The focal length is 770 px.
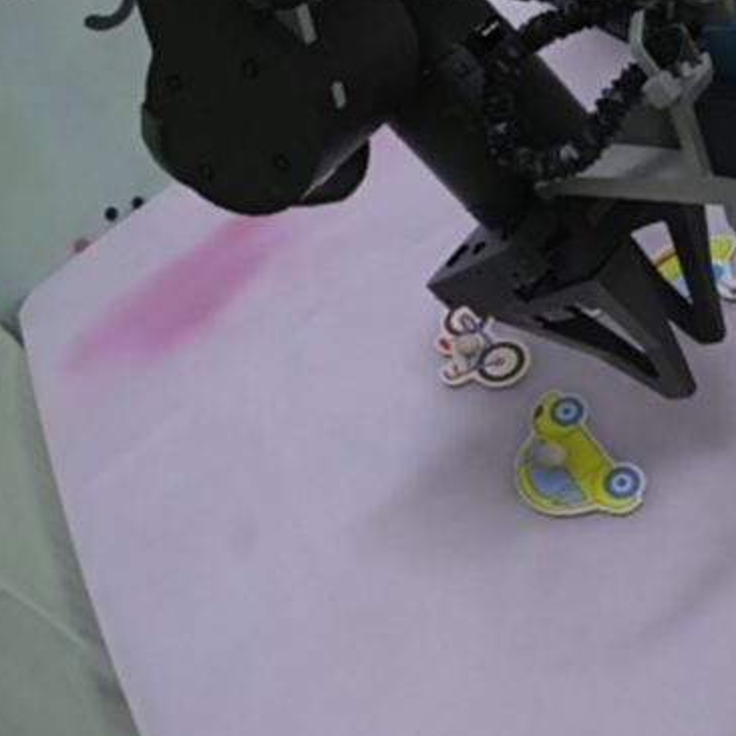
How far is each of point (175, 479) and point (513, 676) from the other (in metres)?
0.226

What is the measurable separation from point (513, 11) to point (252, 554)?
52.6cm

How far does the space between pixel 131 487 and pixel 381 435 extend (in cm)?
15.8

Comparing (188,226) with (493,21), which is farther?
(188,226)

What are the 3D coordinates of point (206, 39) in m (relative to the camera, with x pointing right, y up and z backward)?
(-0.042, 0.080, -0.178)

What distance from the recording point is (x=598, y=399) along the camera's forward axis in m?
0.355

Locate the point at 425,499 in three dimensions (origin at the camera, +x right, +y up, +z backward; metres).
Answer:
(0.026, -0.061, -0.358)

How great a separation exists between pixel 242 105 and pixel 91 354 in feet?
1.296

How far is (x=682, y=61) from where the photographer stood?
505 millimetres

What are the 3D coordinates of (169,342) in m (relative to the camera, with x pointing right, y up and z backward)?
(-0.133, 0.017, -0.510)

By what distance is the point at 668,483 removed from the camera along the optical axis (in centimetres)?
31.4

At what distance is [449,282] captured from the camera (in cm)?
26.6

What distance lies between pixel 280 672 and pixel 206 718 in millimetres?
44

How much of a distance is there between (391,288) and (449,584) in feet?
0.638

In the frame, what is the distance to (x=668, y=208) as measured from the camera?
0.852 feet

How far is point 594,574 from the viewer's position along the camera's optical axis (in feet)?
0.992

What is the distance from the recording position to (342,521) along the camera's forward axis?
0.368 metres

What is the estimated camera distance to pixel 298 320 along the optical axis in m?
0.472

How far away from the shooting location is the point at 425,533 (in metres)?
0.346
